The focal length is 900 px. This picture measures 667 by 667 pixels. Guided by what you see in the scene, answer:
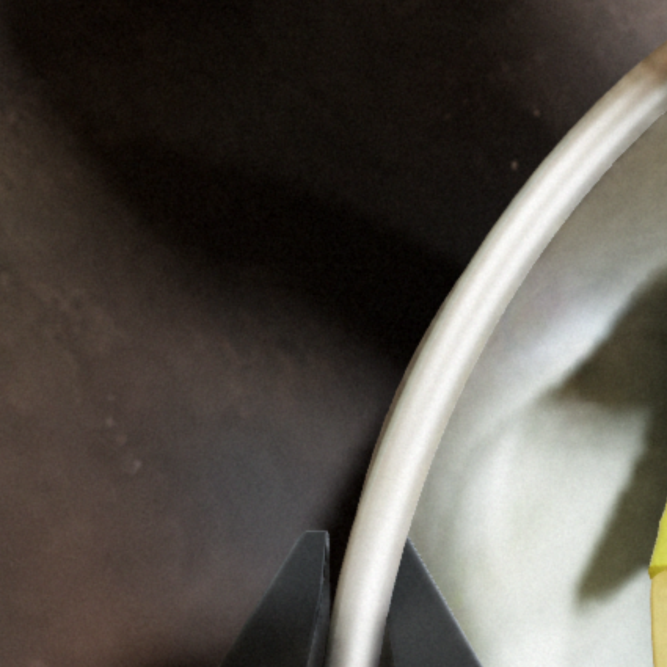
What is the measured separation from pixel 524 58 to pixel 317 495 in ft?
0.35

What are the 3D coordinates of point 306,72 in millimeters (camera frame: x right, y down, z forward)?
(-6, -55, 188)

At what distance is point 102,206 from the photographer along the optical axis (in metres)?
0.18

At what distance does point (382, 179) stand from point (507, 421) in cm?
6.1

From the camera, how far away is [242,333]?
192 mm

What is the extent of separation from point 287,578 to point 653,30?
0.16m

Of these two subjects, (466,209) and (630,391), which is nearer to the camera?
(630,391)

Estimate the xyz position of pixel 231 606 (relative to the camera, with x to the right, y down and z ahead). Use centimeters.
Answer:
(-2.2, 5.9, 19.9)

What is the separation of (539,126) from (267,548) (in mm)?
111

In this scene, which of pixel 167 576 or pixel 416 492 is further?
pixel 167 576

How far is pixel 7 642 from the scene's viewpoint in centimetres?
19.1

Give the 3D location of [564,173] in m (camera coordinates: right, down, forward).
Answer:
(0.021, -0.015, 0.081)

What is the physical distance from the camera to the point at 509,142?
198mm

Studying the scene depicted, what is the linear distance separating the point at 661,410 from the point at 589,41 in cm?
8.5

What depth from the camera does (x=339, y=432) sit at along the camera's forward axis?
0.653 feet

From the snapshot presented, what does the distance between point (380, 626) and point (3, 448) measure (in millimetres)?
125

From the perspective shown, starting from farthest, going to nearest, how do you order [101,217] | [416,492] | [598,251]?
[101,217] → [598,251] → [416,492]

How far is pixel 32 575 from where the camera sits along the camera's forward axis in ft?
0.62

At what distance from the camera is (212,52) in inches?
7.21

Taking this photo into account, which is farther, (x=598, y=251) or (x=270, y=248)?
(x=270, y=248)

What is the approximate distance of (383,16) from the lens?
0.621ft

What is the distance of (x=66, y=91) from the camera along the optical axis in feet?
0.59

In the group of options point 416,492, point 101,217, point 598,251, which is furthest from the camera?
point 101,217
